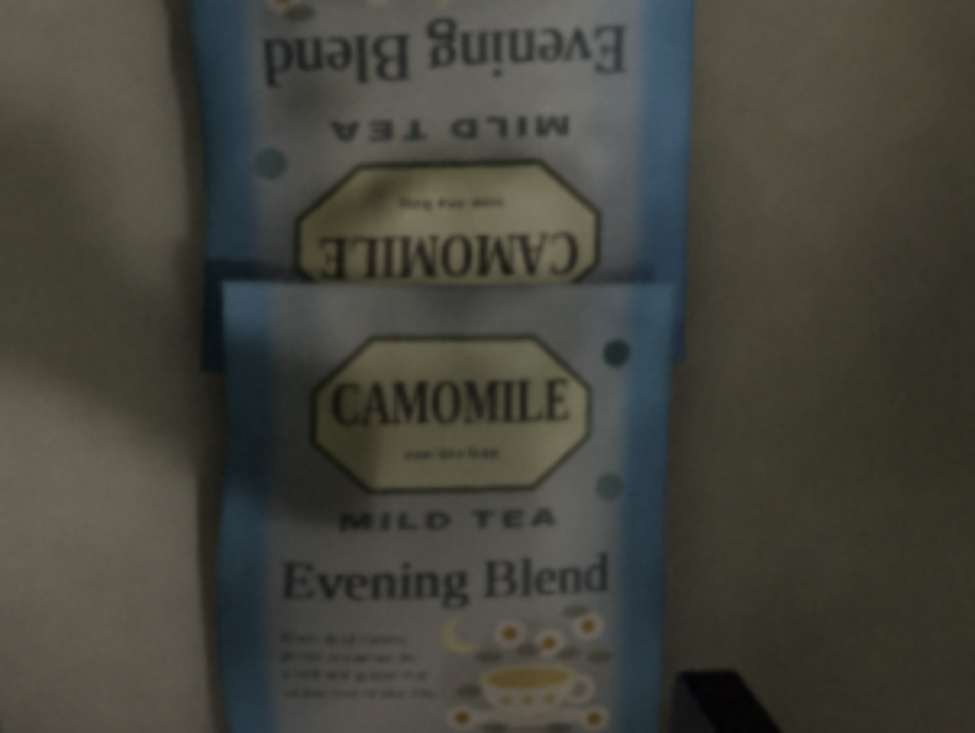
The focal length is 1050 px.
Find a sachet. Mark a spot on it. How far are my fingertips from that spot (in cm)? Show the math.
Where the fingertips would meet: at (340, 699), depth ≈ 13.5 cm
Sachet: at (527, 489), depth ≈ 15.5 cm
Forward = object depth − fingertip depth = 15.5 − 13.5 = 2.0 cm
Right of the fingertips ≈ 2.7 cm
Down from the fingertips ≈ -2.5 cm
Distance = √(forward² + right² + down²) = √(2.0² + 2.7² + (-2.5)²) = 4.2 cm
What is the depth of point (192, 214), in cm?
14.7
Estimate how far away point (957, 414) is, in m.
0.158
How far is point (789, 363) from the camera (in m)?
0.155
